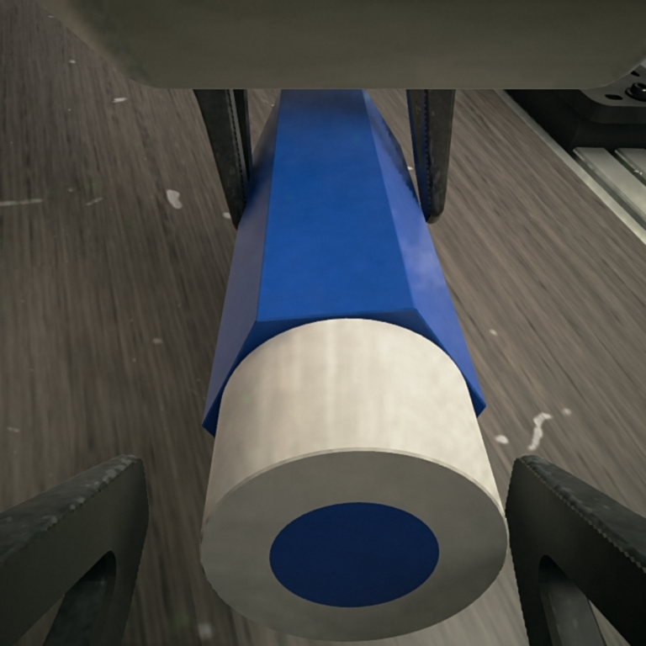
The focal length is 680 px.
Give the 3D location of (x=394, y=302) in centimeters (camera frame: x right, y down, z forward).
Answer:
(1.0, -0.3, 9.9)

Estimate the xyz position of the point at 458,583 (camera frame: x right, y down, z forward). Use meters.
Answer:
(0.018, 0.035, 0.092)

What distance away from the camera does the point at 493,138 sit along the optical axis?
0.37 meters

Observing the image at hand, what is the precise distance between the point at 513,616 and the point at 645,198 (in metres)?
0.26

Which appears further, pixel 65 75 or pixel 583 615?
pixel 65 75

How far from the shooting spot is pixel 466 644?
0.537 feet

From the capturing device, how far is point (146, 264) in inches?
9.44

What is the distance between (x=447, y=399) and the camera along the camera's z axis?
9.0 cm

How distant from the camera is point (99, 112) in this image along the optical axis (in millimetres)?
308

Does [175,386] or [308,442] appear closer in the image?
[308,442]

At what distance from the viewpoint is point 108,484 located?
0.09m

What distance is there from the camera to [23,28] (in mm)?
353

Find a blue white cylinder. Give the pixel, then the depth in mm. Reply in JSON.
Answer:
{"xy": [312, 513], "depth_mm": 83}

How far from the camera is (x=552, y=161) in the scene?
1.189 feet

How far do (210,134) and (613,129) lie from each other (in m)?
0.29

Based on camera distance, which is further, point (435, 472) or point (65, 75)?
point (65, 75)

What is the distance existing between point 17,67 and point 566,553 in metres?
0.33

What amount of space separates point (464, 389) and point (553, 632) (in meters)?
0.04
